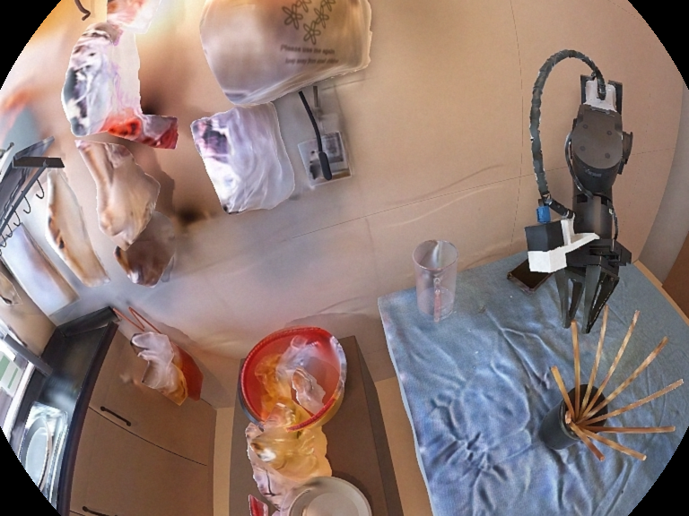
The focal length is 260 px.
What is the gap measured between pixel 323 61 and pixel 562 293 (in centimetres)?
42.9

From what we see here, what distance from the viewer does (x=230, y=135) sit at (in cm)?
33.2

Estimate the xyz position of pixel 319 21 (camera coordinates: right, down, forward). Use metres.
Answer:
(-0.032, -0.312, 0.248)

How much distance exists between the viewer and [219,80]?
277 millimetres

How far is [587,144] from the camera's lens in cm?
15.7

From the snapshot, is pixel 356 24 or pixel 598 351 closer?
pixel 598 351

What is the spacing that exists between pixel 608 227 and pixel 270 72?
16.90 inches

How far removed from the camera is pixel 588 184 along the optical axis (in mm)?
185

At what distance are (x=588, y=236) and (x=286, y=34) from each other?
39.1cm

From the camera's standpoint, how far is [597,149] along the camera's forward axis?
0.15 metres

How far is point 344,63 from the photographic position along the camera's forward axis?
34.0 centimetres

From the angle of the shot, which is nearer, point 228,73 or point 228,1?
point 228,1

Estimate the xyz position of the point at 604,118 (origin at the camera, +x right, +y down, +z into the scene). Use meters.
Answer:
(0.252, -0.135, 0.140)

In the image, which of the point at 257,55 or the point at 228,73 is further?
the point at 228,73

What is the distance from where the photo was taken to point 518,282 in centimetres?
51.3

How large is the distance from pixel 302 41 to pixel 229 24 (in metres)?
0.09

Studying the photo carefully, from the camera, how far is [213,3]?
0.20 metres

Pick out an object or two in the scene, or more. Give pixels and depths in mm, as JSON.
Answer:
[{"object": "white hanging bag", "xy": [224, 142], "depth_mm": 332}, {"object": "wooden chopstick", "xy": [574, 329], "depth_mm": 216}, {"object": "clear glass mug", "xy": [437, 256], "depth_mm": 512}]
